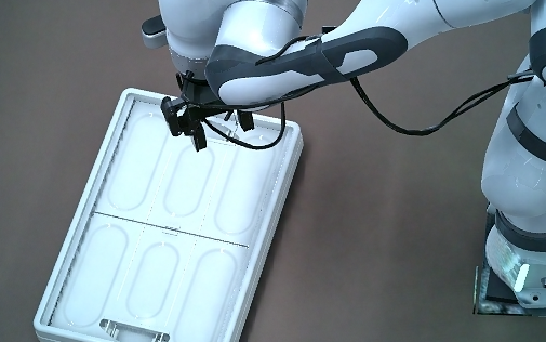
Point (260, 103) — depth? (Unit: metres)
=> 2.30m
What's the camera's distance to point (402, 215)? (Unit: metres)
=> 2.86m
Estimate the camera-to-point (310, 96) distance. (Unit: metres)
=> 2.98m
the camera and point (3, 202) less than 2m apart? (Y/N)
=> N
